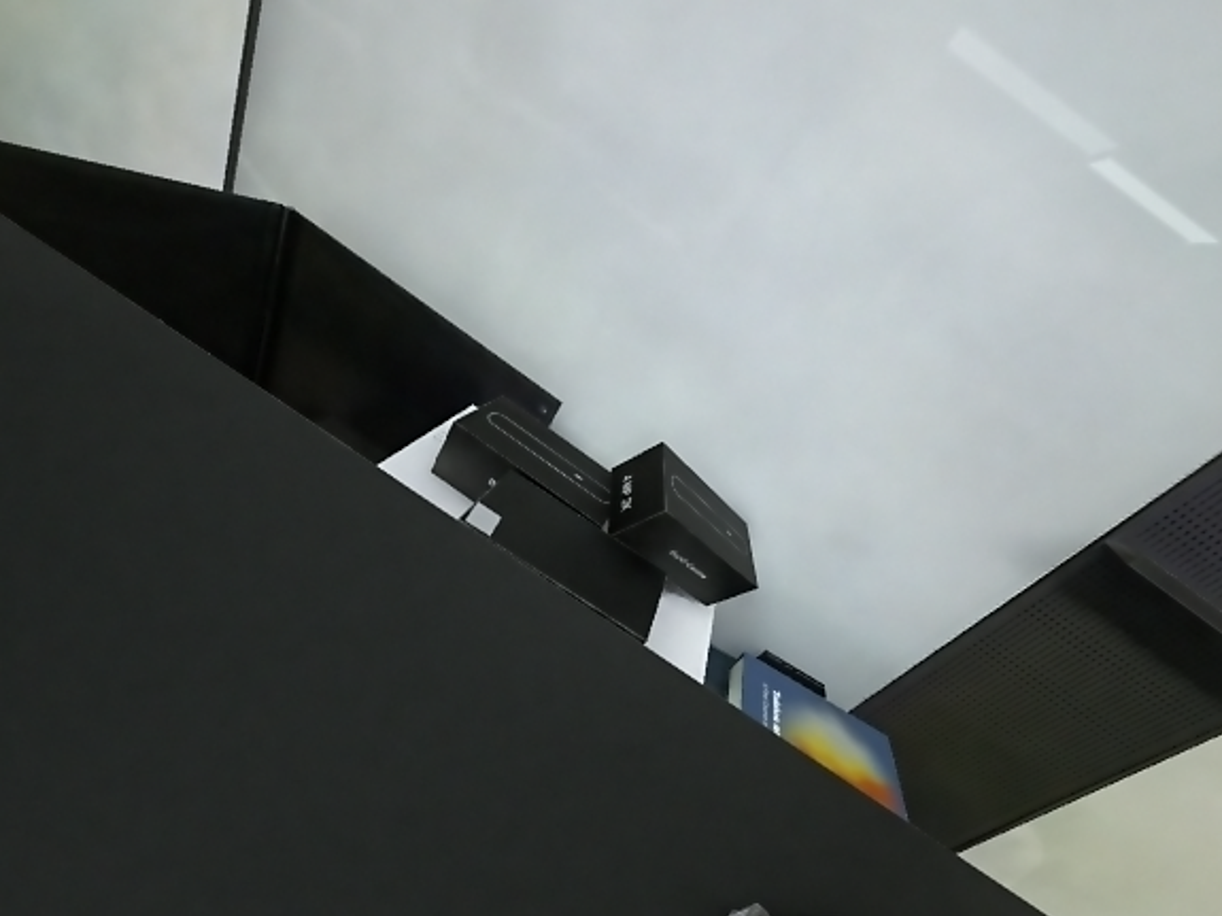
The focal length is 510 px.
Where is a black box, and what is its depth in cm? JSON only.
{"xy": [538, 462], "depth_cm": 56.4}
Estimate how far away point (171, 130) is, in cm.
70.4
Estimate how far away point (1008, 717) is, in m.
0.719
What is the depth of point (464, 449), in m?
0.547
